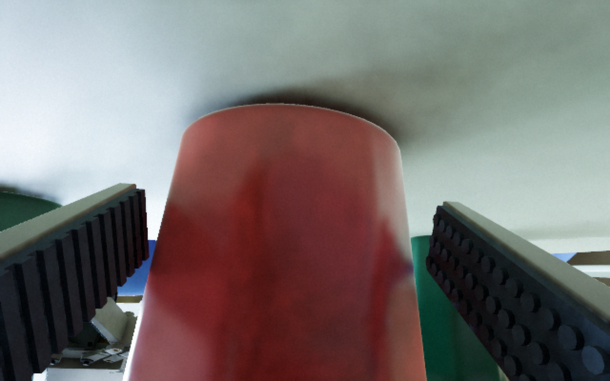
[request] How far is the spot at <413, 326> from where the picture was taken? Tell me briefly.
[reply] Close to 8.2 cm.
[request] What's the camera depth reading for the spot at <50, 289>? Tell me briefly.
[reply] 5.4 cm or so.
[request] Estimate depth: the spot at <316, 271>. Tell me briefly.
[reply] About 6.6 cm.
